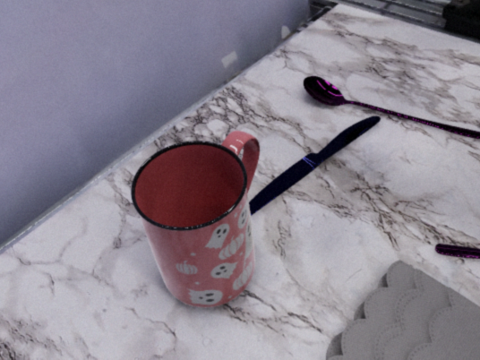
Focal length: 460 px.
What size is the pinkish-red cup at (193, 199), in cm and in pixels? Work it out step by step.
Actual size: about 14.0 cm
Endpoints: (189, 305), (196, 140)
Apparent size = sqrt((196 - 189)^2 + (305 - 140)^2) = 165 px
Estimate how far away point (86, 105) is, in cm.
53.6
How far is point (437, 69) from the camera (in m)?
0.597
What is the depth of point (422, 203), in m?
0.449
